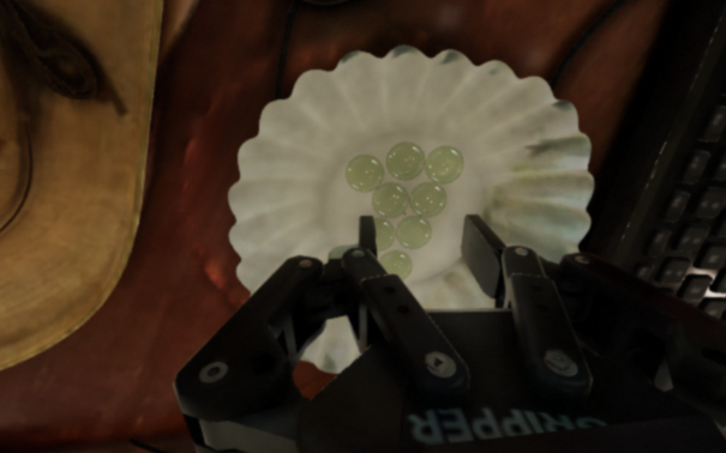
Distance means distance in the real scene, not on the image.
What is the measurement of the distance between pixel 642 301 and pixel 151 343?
251 millimetres

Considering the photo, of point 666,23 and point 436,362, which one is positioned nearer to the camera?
point 436,362

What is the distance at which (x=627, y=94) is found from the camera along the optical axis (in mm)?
168

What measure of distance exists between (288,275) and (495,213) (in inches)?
4.78

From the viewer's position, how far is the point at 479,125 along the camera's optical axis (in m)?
0.160

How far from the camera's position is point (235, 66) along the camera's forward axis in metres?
0.158

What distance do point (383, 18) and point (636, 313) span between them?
5.74 inches

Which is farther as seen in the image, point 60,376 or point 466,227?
point 60,376

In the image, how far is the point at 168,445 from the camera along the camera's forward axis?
0.259m

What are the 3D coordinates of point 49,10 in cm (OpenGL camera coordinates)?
(-11.6, 8.1, -12.7)

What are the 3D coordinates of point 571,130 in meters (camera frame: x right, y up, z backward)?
(0.082, 0.038, -0.135)

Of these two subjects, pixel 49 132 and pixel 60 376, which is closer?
pixel 49 132

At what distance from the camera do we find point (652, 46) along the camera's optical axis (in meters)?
0.160

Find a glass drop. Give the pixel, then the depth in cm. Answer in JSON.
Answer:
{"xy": [391, 206], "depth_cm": 17.6}

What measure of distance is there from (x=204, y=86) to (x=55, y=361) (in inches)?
8.14

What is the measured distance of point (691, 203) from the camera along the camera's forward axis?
169mm

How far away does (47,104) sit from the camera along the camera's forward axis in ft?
0.454

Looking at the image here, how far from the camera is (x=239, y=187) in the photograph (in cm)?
13.6
